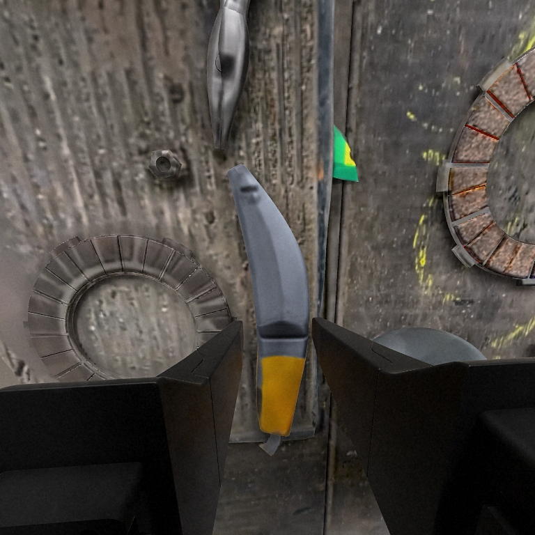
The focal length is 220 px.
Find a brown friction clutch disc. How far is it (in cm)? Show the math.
Position in the image: (464, 207)
Edges: (485, 76), (485, 270)
Size in pixels = 270 − 76 = 194 px
True size ≈ 8.7 cm
Depth = focal length × true size ÷ size in pixels = 220 × 8.7 ÷ 194 = 9.9 cm
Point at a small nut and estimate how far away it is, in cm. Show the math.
Position in the image: (155, 156)
Edges: (154, 174), (175, 156)
Size in pixels = √((175 − 154)² + (174 − 156)²) = 28 px
True size ≈ 1.1 cm
Depth = focal length × true size ÷ size in pixels = 220 × 1.1 ÷ 28 = 8.6 cm
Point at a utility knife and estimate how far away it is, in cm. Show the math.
Position in the image: (286, 275)
Edges: (254, 310), (309, 304)
Size in pixels = √((309 − 254)² + (310 − 304)²) = 55 px
True size ≈ 2.4 cm
Depth = focal length × true size ÷ size in pixels = 220 × 2.4 ÷ 55 = 9.6 cm
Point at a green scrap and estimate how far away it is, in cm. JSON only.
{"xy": [340, 167], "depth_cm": 9.9}
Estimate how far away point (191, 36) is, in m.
0.08
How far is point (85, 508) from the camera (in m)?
0.03
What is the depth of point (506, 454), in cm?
3.3
